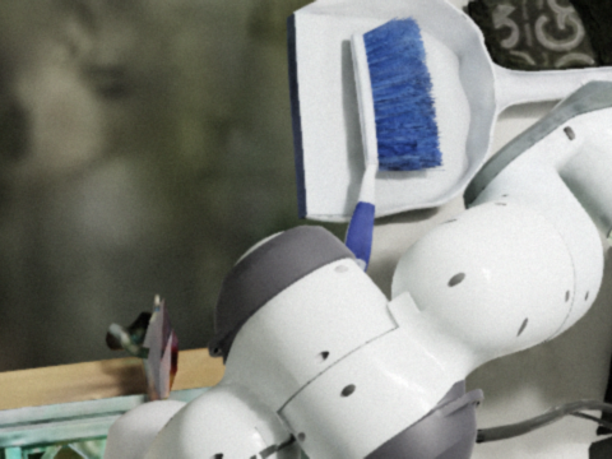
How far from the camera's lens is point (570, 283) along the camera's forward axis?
1.549 m

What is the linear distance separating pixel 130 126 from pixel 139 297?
10.48 inches

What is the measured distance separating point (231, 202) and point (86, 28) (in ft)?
1.147

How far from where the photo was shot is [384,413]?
1.471 metres

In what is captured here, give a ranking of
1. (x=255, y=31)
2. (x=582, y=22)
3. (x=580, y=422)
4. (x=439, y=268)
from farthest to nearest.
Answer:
1. (x=255, y=31)
2. (x=582, y=22)
3. (x=580, y=422)
4. (x=439, y=268)

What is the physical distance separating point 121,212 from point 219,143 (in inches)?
7.04

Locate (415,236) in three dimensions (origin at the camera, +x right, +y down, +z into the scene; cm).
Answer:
(10.9, 0.7, 217.4)

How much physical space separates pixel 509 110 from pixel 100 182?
1.021 meters

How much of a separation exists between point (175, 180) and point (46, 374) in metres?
0.927

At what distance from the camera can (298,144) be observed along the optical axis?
2.198 meters

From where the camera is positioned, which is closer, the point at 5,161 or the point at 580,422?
the point at 580,422

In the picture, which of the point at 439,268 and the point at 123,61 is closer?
the point at 439,268

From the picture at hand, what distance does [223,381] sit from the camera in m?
1.533

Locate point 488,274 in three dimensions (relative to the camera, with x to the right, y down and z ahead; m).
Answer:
(0.125, 0.031, 1.487)

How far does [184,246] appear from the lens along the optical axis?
121.78 inches

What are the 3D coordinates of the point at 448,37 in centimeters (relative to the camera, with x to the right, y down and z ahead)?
(14.7, -19.9, 225.0)

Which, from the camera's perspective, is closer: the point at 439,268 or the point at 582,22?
the point at 439,268

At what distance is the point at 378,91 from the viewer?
2184 millimetres

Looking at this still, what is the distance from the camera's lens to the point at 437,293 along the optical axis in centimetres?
149.1

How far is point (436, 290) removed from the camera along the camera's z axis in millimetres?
1491

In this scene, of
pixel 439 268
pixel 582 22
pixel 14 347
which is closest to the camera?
pixel 439 268

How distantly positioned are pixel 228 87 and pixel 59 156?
27.0cm

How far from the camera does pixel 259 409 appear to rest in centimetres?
151.3
